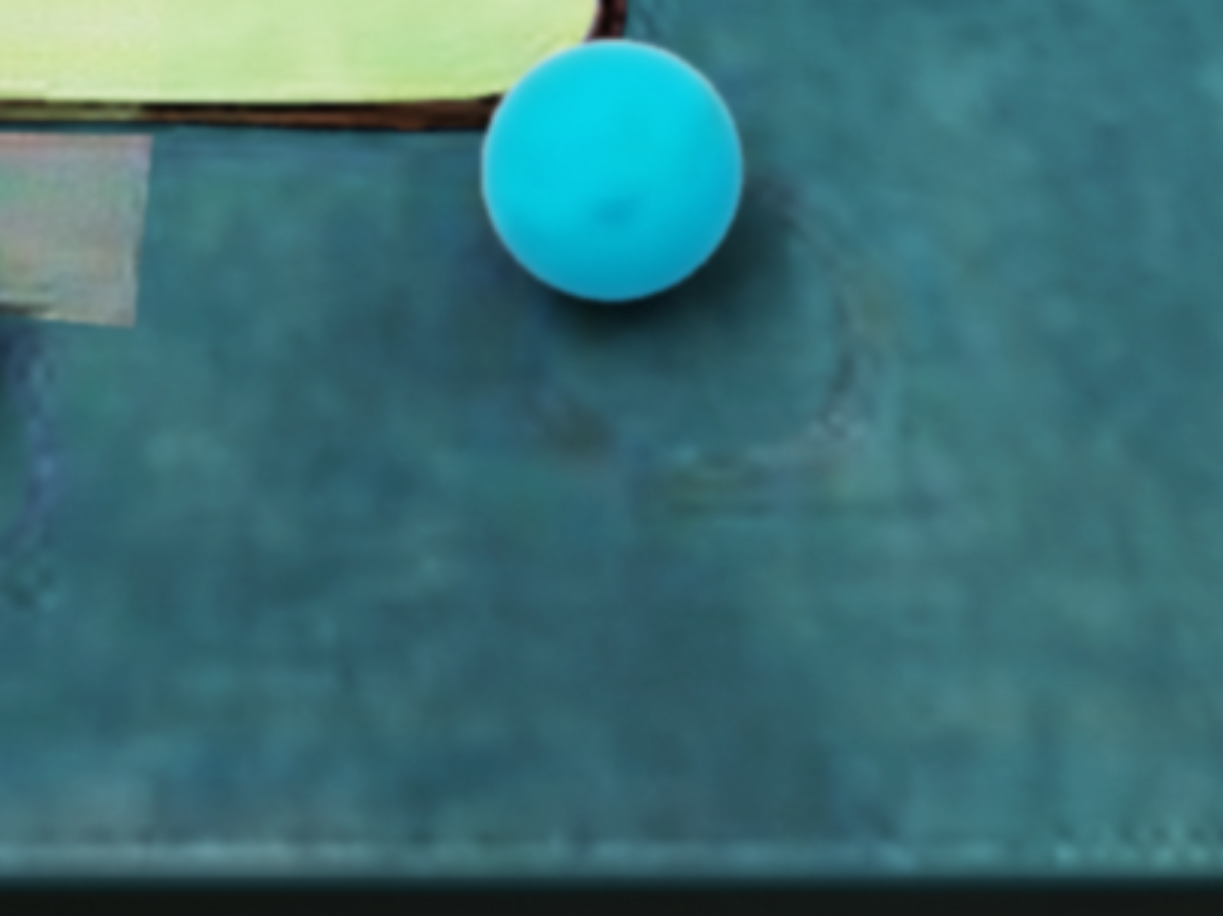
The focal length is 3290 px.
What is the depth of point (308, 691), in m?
0.756
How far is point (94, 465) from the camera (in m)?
0.787
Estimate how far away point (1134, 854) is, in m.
0.745
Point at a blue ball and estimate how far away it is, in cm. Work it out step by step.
Position in the image: (619, 170)
Opposite edges: (611, 39), (611, 300)
Size in pixels = 300 - 39 = 261 px
Actual size: about 6.3 cm
Depth = focal length * actual size / size in pixels = 3290 * 6.3 / 261 = 79.4 cm
